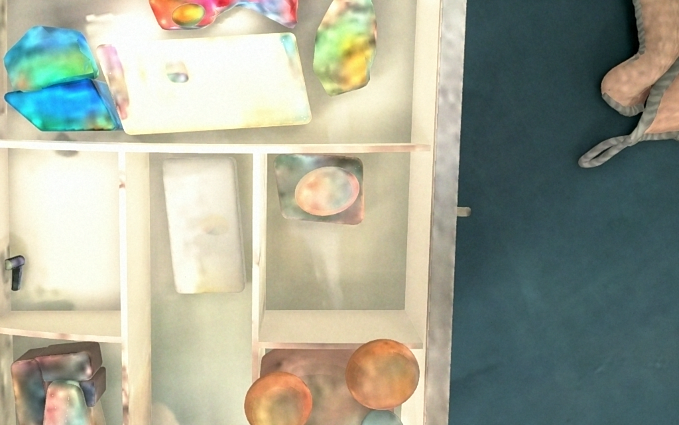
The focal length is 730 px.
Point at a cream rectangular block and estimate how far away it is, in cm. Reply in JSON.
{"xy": [248, 94], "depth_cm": 21.7}
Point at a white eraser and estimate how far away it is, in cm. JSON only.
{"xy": [196, 182], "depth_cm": 22.5}
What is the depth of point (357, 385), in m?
0.19
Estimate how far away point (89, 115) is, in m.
0.21
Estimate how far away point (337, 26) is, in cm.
21.3
